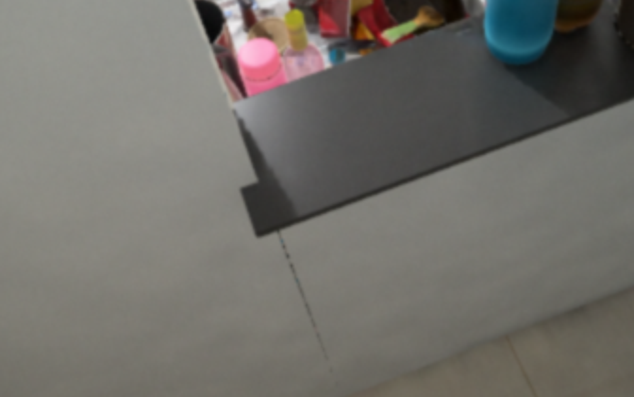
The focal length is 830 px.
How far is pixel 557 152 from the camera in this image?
58.26 inches

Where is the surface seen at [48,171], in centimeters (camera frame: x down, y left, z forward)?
(-3.5, 34.3, 105.0)

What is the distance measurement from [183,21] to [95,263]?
19.89 inches

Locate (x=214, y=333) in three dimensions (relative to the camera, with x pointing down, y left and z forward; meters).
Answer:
(0.266, 0.203, 1.637)

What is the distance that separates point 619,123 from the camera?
146.8 centimetres

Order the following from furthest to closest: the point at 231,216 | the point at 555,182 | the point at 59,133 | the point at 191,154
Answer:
1. the point at 555,182
2. the point at 231,216
3. the point at 191,154
4. the point at 59,133

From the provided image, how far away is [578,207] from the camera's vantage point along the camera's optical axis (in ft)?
5.628

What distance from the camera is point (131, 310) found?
4.728 ft

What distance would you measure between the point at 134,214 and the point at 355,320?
0.764 metres

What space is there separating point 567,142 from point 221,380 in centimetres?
92.1

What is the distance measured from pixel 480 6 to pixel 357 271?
0.685m

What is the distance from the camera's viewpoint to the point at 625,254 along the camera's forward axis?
2.059 meters

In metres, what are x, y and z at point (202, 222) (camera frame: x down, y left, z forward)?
(0.036, 0.176, 1.276)

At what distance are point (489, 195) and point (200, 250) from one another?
0.550 meters

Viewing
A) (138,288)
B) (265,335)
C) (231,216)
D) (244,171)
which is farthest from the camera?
(265,335)

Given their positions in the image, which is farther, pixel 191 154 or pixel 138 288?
pixel 138 288

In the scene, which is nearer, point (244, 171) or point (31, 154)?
point (31, 154)

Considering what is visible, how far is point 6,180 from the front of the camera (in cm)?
103.8

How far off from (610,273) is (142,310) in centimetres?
126.5

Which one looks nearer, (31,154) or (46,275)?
(31,154)

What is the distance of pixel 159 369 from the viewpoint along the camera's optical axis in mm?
1694

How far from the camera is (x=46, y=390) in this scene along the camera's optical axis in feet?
5.238

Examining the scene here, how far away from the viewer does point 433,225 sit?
5.128ft
